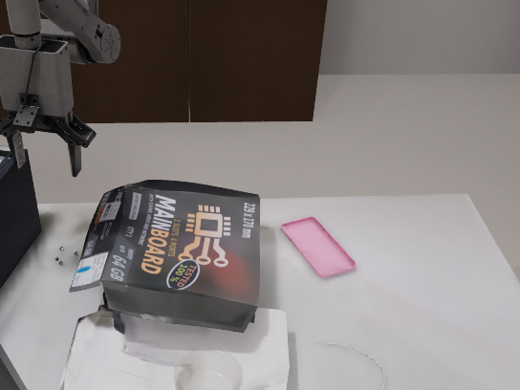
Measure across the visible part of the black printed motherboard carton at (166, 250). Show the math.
Physical size ≈ 28.8 cm
Edge pixels: (85, 239), (259, 264)
Size in pixels = √((259 − 85)² + (264 − 239)²) = 176 px
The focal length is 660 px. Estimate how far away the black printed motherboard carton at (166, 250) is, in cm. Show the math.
Distance = focal length × physical size / size in pixels = 660 × 28.8 / 176 = 108.0 cm
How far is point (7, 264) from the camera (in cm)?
116.3
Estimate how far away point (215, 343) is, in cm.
100.1
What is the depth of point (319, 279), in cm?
118.9
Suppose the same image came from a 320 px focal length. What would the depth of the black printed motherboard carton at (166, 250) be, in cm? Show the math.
Distance = focal length × physical size / size in pixels = 320 × 28.8 / 176 = 52.4 cm
